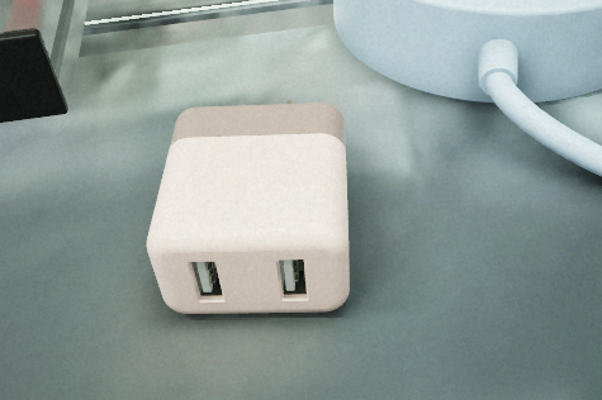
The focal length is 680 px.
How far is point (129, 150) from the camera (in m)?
0.20
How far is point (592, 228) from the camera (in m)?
0.17
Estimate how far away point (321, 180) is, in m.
0.14
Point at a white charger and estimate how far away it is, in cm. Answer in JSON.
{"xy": [256, 252], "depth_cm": 13.6}
